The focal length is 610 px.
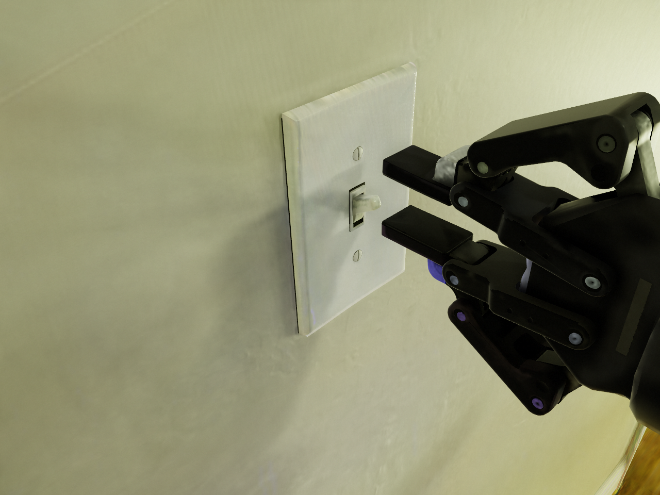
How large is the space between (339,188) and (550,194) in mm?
96

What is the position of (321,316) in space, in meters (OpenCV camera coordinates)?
(-0.004, 0.036, 0.319)

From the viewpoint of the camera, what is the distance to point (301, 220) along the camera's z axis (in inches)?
10.86

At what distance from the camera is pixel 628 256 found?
20.0cm

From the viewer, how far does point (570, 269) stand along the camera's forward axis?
0.688 ft

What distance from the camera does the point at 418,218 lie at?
0.284m

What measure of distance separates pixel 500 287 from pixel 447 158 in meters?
0.055

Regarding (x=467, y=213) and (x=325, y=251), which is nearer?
(x=467, y=213)

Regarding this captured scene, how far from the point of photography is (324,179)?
27.5 cm

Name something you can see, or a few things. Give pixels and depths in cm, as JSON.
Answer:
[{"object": "light switch toggle", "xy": [358, 204], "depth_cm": 29.7}]

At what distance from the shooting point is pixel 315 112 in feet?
0.829

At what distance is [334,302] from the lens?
1.057ft

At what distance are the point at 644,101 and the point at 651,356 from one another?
0.079 meters

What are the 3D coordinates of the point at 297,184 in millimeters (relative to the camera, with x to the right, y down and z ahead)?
(-14, -27, 265)

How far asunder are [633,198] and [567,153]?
0.025 m

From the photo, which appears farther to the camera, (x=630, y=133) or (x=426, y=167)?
(x=426, y=167)

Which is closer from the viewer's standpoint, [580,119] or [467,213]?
[580,119]

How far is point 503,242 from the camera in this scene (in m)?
0.226
